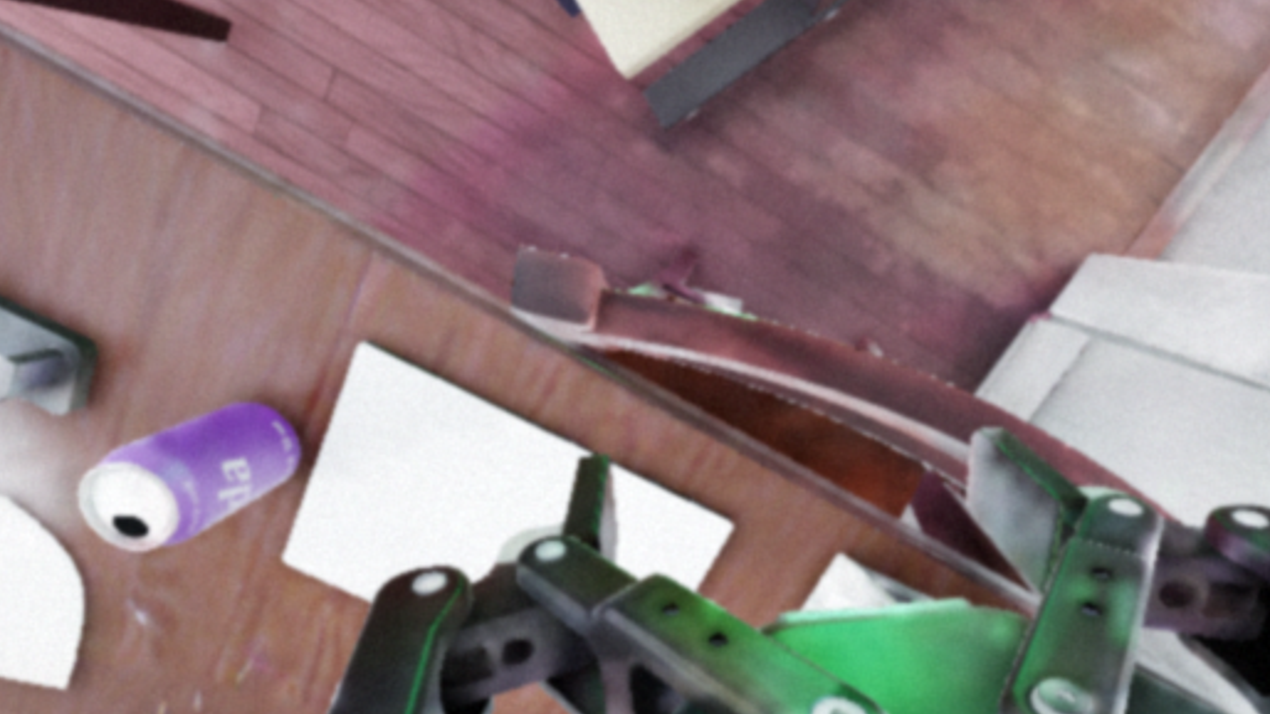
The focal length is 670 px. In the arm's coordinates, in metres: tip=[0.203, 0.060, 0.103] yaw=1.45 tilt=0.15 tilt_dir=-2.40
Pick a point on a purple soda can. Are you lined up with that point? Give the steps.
Purple soda can: pixel (156, 500)
Going straight down, the gripper lands at: (763, 353)
Gap right in the picture ≈ -0.353 m
Gap up in the picture ≈ -0.087 m
Picture right, in the arm's axes = (cos(yaw), sin(yaw)) = (cos(1.45), sin(1.45)) = (0.121, 0.993)
Picture up, in the arm's axes = (-sin(yaw), cos(yaw)) = (-0.993, 0.121)
Move = gap right × picture right + gap up × picture up = -0.353 × (0.121, 0.993) + (-0.087) × (-0.993, 0.121) = (0.044, -0.361) m
Target = tip + move = (0.203, 0.060) + (0.044, -0.361) = (0.247, -0.301) m
Length of the move = √(0.044² + (-0.361)²) = 0.364 m
Lined up (within 0.02 m)? 0.364 ≥ 0.02, so no
